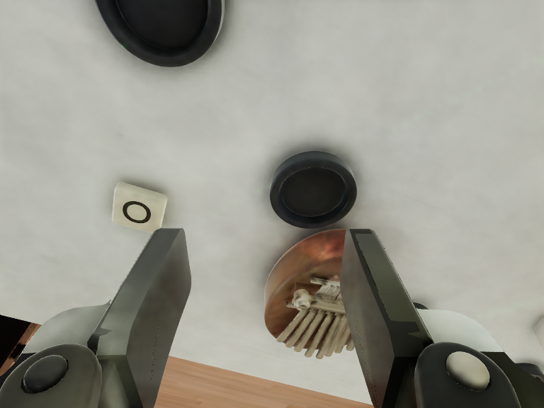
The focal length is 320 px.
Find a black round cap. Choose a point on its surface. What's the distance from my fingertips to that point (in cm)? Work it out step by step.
Where the fingertips would meet: pixel (266, 248), depth ≈ 9.1 cm
Black round cap: pixel (314, 178), depth ≈ 11.5 cm
Ahead = object depth - fingertip depth = 11.5 - 9.1 = 2.4 cm
Right of the fingertips ≈ 1.7 cm
Down from the fingertips ≈ -2.2 cm
Distance = √(ahead² + right² + down²) = √(2.4² + 1.7² + (-2.2)²) = 3.7 cm
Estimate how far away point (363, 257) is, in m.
0.07
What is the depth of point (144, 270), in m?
0.07
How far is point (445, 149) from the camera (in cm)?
11.2
